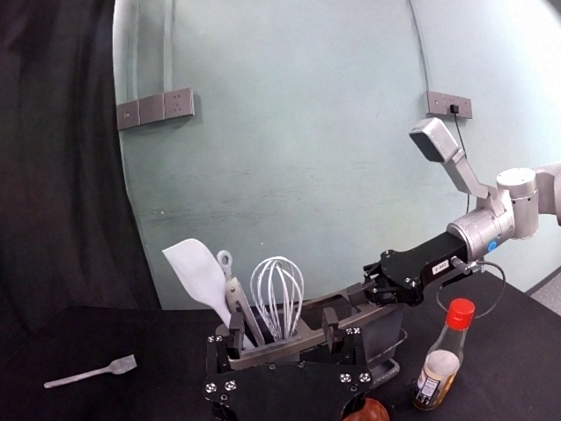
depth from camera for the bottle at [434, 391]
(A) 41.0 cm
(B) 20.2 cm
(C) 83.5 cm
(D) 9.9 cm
B
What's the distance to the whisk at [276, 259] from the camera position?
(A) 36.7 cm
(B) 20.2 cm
B
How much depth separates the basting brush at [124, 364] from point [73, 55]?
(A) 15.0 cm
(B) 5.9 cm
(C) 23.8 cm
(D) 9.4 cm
A
